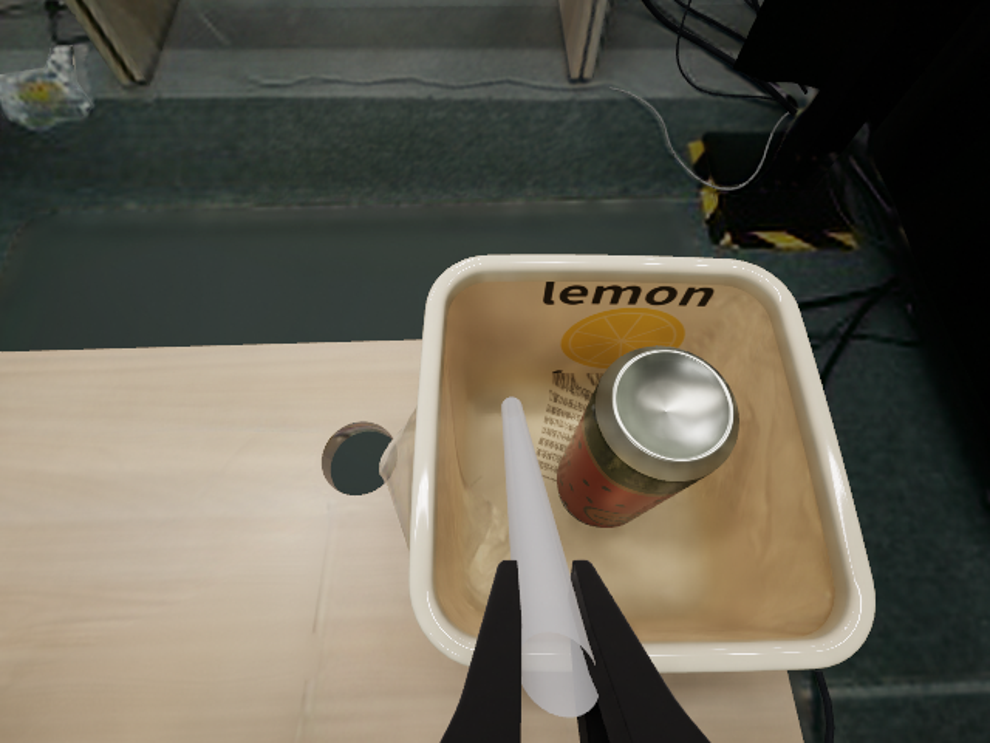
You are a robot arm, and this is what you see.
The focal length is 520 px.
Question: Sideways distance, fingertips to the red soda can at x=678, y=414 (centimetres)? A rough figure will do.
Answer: right 6 cm

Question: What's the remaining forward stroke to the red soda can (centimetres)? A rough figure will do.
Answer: about 10 cm

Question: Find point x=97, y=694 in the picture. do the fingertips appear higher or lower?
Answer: higher

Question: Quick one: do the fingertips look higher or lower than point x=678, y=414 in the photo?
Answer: lower

